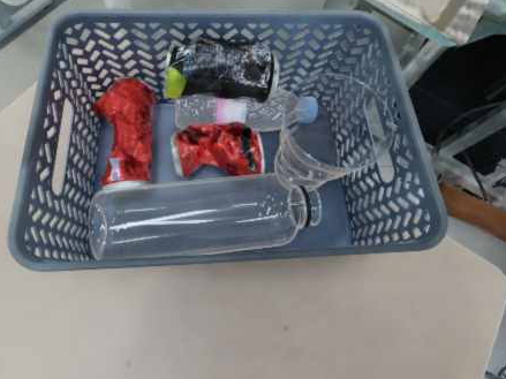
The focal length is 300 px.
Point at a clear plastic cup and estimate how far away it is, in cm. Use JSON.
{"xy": [333, 105], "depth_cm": 30.1}
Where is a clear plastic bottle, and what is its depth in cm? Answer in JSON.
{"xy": [194, 232], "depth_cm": 26.4}
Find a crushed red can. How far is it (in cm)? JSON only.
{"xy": [242, 158], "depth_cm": 31.9}
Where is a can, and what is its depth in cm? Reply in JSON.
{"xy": [213, 68], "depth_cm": 29.6}
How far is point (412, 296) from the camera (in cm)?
32.4
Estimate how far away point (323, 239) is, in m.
0.338
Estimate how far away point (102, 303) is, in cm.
30.5
